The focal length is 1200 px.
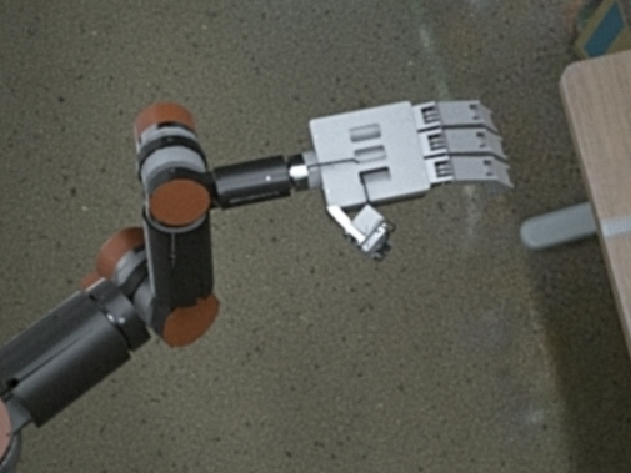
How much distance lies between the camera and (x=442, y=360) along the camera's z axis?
236.1 centimetres

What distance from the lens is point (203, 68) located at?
253.0cm

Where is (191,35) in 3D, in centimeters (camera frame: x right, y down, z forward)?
(-25.8, -41.9, 254.8)

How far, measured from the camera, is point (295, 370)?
237.6 cm

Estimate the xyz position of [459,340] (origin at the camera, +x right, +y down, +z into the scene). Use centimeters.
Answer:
(28.6, 20.7, 236.7)

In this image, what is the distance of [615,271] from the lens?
1454 mm

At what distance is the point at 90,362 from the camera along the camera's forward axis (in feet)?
4.746

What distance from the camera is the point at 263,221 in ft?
8.033

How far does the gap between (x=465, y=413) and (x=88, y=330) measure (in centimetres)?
108.1

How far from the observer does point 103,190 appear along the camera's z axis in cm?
248.5

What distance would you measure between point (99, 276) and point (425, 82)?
1135mm

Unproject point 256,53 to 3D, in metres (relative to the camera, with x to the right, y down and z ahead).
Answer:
(-0.122, -0.381, 2.530)

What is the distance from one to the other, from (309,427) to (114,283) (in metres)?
0.917

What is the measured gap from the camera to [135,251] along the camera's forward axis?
1515 millimetres

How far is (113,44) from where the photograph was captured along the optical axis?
8.383 ft

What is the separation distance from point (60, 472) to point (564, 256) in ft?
3.588

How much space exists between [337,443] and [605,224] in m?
1.017

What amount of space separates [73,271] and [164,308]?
1037 millimetres
